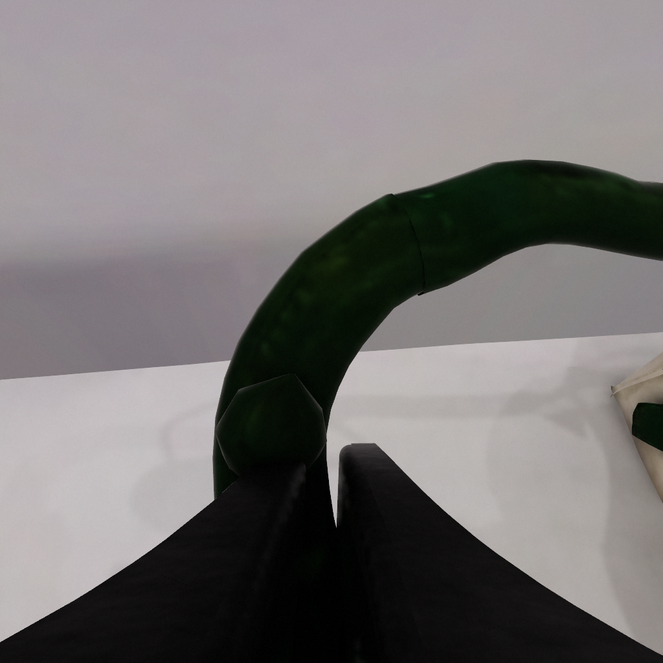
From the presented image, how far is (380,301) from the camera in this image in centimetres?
7.4

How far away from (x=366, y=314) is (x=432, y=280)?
0.01 metres

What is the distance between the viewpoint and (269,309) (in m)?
0.07

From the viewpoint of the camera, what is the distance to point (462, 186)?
0.07 meters

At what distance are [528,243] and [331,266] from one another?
0.114 feet

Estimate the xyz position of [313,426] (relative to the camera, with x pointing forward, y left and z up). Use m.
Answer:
(0.067, 0.003, -0.014)

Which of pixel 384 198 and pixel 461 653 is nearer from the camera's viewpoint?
pixel 461 653

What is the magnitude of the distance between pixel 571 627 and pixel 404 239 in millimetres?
54

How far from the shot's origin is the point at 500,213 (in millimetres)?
74

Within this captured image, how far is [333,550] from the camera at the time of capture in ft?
0.22

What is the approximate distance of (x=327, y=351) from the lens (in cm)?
7.1

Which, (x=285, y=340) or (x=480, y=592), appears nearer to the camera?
(x=480, y=592)

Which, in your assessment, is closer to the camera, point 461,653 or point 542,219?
point 461,653

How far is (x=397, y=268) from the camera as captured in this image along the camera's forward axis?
7.3 cm

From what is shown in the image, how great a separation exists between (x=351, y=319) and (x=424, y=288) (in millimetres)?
15

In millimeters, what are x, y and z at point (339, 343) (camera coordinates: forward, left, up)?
(72, -1, -2)

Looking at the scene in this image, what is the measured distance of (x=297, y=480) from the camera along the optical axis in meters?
0.06
